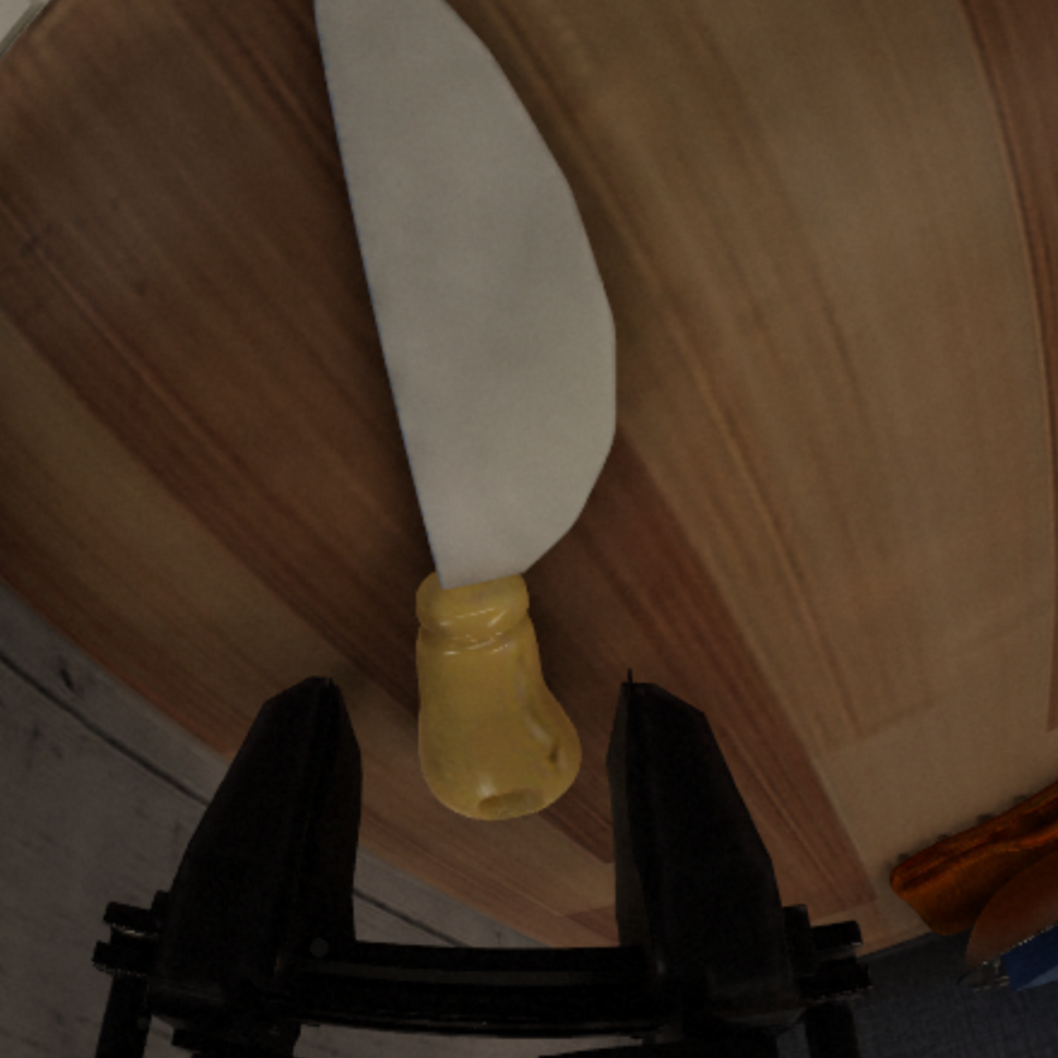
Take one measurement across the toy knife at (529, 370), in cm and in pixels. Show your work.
True span ≈ 2.5 cm
Opposite edges: (392, 390), (615, 358)
Span in pixels = sqrt((615 - 392)^2 + (390 - 358)^2) = 225 px
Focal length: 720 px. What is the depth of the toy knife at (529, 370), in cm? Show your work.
Depth = focal length * true span / span in pixels = 720 * 2.5 / 225 = 8.0 cm
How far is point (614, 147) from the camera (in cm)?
6.8
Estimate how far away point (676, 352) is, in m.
0.08
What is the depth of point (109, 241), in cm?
7.2
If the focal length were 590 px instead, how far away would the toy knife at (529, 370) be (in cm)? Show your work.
Depth = focal length * true span / span in pixels = 590 * 2.5 / 225 = 6.6 cm
